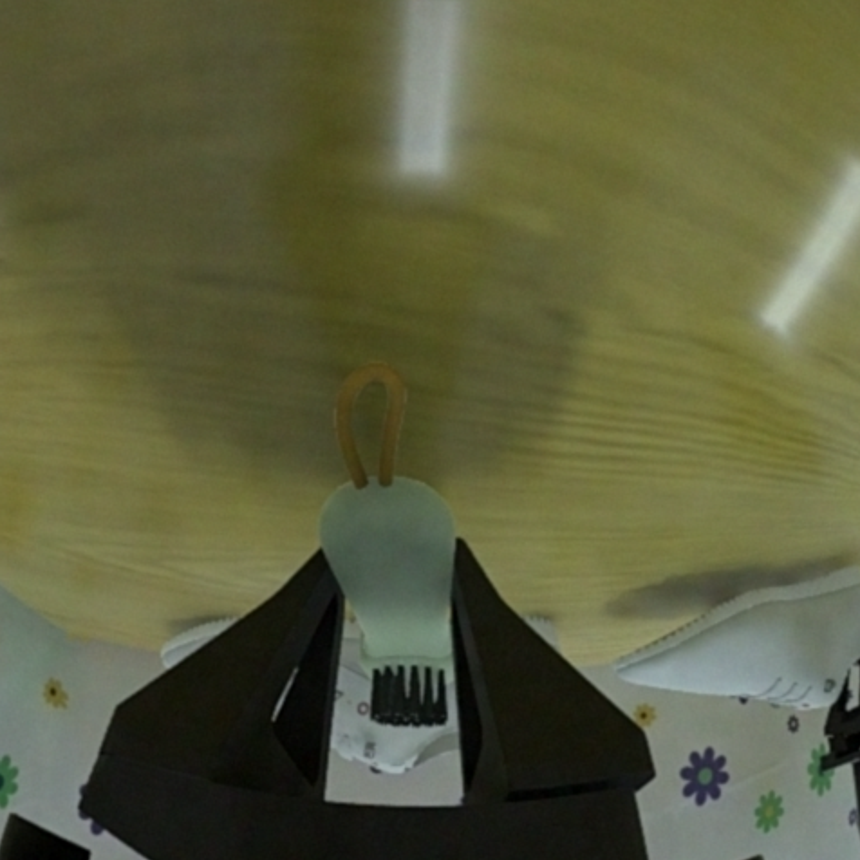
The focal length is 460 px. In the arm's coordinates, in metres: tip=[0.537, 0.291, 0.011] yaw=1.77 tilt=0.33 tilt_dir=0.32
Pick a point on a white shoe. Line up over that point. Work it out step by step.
White shoe: pixel (783, 644)
Where the gripper would land: (396, 473)
Offset right in the picture ≈ 0.218 m
Offset up in the picture ≈ -0.117 m
Picture right, in the arm's axes = (cos(yaw), sin(yaw)) = (cos(1.77), sin(1.77)) = (-0.198, 0.980)
Picture up, in the arm's axes = (-sin(yaw), cos(yaw)) = (-0.980, -0.198)
Move = offset right * picture right + offset up * picture up = 0.218 * (-0.198, 0.980) + (-0.117) * (-0.980, -0.198) = (0.071, 0.237) m
Target = tip + move = (0.537, 0.291) + (0.071, 0.237) = (0.608, 0.528) m
Distance to move = sqrt(0.071^2 + 0.237^2) = 0.247 m
Lined up already (within 0.02 m)? 0.247 >= 0.02, so no
